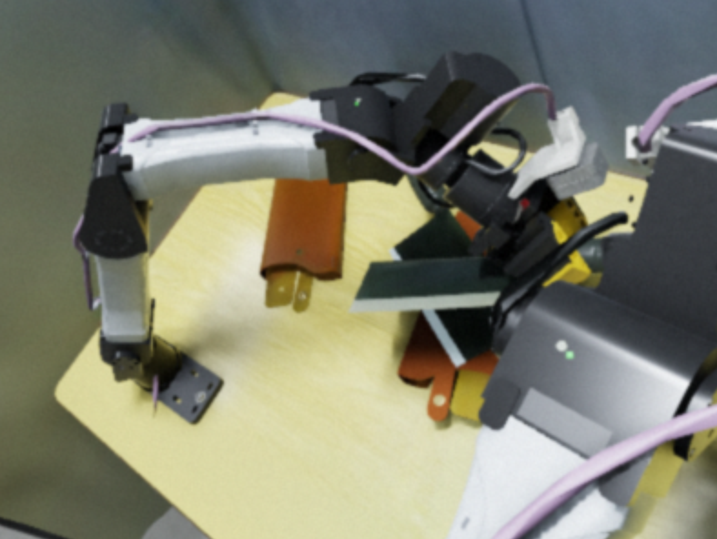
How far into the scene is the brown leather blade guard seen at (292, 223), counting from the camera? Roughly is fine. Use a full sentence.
The image puts the brown leather blade guard seen at (292, 223) at a depth of 1.02m.
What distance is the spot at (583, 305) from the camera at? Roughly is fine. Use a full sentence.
The range from the camera to the spot at (583, 305) is 0.31m.
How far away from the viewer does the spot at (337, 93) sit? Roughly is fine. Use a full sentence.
In camera coordinates, the spot at (337, 93) has a depth of 0.64m.
